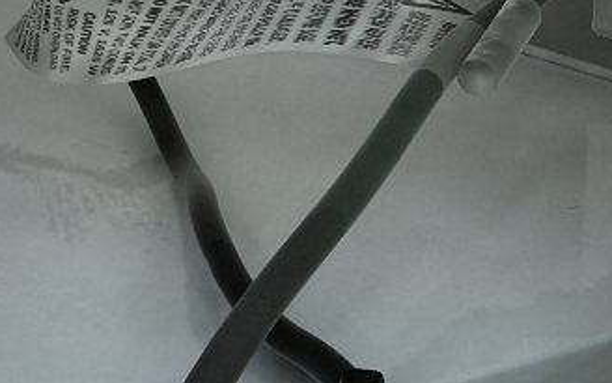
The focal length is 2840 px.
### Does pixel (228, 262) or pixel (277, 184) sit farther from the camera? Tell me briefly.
Pixel (277, 184) is farther.

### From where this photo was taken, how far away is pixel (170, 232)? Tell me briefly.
Depth: 63.5 centimetres.

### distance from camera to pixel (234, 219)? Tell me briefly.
I'd say 64.5 centimetres.

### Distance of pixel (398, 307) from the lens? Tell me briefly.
Roughly 59.0 centimetres from the viewpoint.

